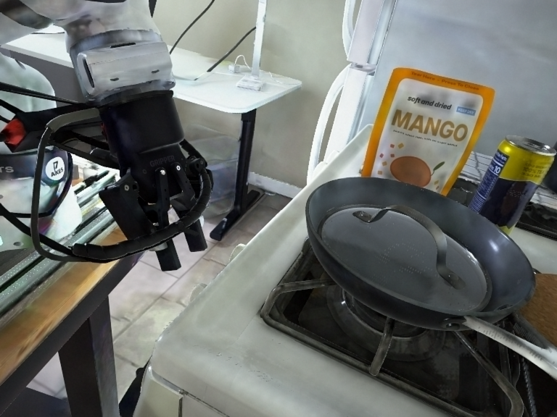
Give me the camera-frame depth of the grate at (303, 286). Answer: 12.7 inches.
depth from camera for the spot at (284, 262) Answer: 15.9 inches.
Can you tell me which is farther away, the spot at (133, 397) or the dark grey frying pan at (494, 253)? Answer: The spot at (133, 397).
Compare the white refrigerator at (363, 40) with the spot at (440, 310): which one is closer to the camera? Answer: The spot at (440, 310).
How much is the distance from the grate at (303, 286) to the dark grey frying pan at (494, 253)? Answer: 7.9 inches.
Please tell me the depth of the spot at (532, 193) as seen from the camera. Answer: 17.0 inches.
